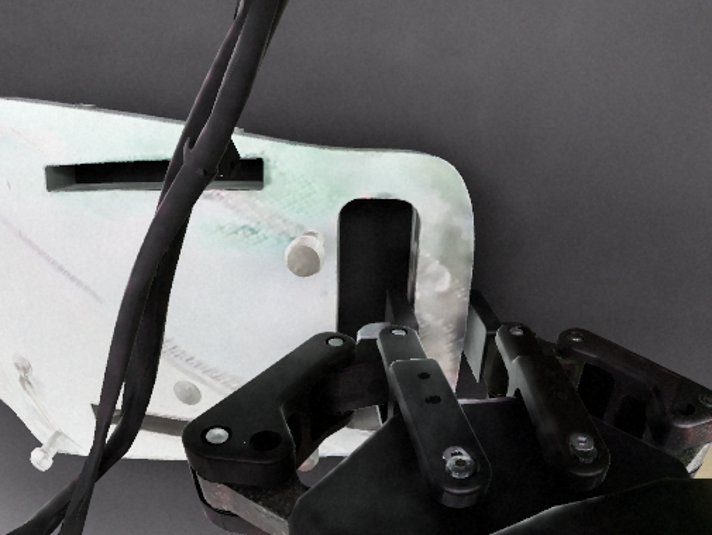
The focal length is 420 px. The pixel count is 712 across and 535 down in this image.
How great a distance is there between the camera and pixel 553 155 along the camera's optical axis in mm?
153

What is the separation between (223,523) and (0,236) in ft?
0.529

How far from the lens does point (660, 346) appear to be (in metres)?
0.182

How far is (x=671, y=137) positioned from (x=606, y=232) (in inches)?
2.24

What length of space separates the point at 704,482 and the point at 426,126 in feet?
0.466

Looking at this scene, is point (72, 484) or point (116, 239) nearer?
point (72, 484)

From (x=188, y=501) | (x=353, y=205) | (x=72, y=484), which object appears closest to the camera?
(x=72, y=484)

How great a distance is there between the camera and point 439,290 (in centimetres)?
14.7

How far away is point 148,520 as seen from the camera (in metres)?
0.228

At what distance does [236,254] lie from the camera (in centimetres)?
14.4

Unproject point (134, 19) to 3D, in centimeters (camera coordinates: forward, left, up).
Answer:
(13.5, 9.2, 10.1)

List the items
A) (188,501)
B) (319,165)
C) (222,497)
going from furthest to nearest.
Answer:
(188,501), (319,165), (222,497)

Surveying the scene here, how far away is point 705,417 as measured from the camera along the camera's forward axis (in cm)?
7.2

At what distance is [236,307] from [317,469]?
110mm

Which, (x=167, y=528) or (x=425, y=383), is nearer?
(x=425, y=383)

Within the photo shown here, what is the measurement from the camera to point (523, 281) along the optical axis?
6.69 inches

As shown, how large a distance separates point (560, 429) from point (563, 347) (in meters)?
0.050

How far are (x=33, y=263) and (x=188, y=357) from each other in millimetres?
83

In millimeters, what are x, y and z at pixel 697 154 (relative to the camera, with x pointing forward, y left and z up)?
(150, -164, 52)

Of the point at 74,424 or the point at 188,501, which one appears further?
the point at 188,501

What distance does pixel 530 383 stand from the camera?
88 millimetres

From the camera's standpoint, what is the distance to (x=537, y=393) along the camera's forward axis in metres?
0.084

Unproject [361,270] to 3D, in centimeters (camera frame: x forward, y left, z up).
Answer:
(16.9, -0.2, -0.1)
